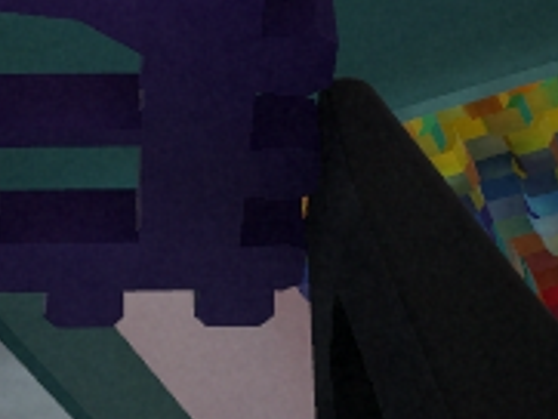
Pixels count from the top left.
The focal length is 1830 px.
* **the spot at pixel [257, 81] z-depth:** 11.6 centimetres
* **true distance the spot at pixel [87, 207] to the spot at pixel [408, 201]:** 3.2 centimetres
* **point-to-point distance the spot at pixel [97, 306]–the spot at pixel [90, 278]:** 0.4 centimetres
